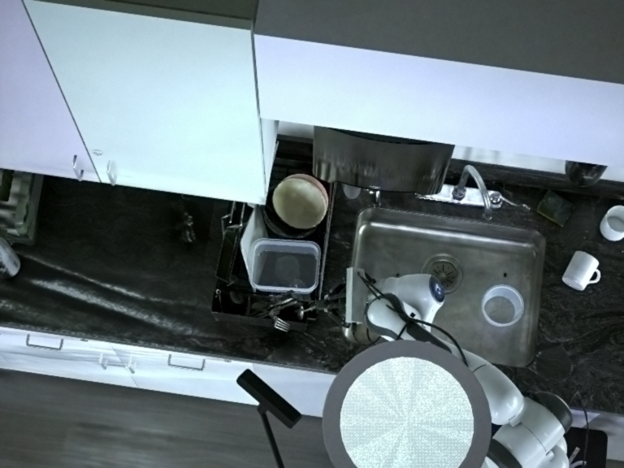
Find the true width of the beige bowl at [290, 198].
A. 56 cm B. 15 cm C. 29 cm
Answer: B
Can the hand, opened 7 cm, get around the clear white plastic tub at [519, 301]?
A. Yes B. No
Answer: B
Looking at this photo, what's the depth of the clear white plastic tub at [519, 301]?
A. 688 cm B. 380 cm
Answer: B
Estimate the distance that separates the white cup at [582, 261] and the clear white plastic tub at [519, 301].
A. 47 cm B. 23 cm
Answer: B
